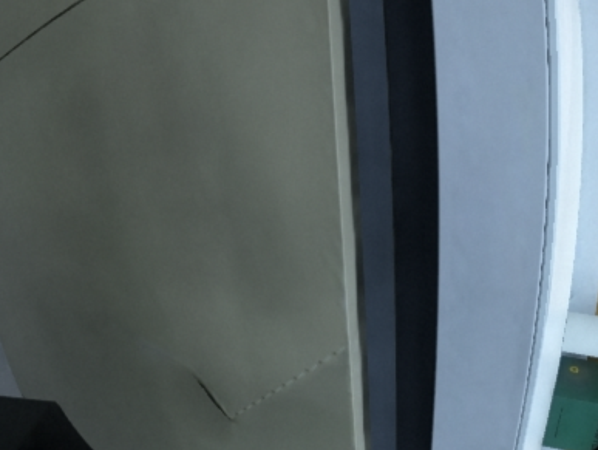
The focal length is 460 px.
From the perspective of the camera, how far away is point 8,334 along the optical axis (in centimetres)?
57.5

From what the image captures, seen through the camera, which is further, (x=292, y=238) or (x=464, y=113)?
(x=292, y=238)

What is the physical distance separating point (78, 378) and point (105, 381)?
0.241 ft

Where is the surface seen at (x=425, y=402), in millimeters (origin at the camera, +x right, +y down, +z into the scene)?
(77, 108, 259)

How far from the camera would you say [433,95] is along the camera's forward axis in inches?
8.37

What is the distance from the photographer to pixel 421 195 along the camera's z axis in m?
0.230

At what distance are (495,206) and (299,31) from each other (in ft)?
0.355

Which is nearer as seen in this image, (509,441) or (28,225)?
(509,441)

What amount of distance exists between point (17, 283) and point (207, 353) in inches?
13.44

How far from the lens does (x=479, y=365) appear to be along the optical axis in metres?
0.158

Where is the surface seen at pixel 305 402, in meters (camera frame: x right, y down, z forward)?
(0.002, 0.097, 0.239)

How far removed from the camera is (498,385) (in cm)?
15.5

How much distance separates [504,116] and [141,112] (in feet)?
0.663

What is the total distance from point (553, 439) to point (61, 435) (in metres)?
0.788

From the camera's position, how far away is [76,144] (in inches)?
12.19

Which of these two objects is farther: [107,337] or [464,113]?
[107,337]

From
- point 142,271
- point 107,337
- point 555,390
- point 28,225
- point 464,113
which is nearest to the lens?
point 464,113

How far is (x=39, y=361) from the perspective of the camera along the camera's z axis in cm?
50.9

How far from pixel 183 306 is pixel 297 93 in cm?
15.5

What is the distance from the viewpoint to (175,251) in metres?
0.268

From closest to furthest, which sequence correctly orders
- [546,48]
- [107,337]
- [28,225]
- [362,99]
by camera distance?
[546,48] < [362,99] < [107,337] < [28,225]

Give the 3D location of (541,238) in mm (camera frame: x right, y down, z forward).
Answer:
(78, 3, 135)

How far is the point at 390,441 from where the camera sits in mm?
270
